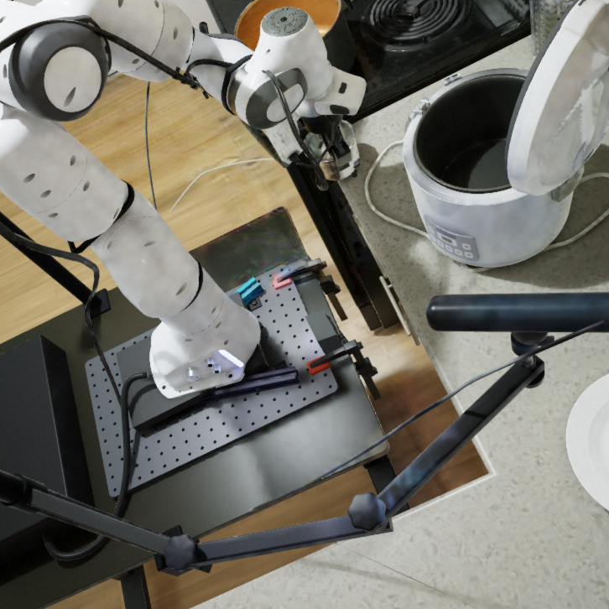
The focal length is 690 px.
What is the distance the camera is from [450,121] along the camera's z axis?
3.872 ft

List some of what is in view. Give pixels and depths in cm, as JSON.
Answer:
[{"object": "rice cooker", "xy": [543, 128], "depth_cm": 79.3}]

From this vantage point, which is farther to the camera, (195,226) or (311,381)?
(195,226)

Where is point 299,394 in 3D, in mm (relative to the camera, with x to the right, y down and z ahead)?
(-8, 162, 1249)

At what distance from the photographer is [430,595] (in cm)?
98.8

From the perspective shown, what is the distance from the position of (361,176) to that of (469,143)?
0.24 metres

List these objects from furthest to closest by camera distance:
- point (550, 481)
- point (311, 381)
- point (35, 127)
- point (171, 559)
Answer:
point (311, 381) > point (550, 481) > point (35, 127) > point (171, 559)

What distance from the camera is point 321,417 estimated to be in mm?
1230

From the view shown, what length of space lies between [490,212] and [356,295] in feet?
3.24

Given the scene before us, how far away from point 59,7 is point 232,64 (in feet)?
1.09

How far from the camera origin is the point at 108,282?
2.72 meters

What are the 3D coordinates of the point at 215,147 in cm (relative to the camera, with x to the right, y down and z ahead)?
(-37.2, -65.5, 288.8)

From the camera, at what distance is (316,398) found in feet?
4.05

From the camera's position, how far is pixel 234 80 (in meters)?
1.05

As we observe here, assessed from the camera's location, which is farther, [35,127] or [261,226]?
[261,226]

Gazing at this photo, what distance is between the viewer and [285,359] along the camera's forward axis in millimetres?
1291

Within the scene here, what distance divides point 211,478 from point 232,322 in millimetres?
282

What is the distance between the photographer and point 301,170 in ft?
5.05
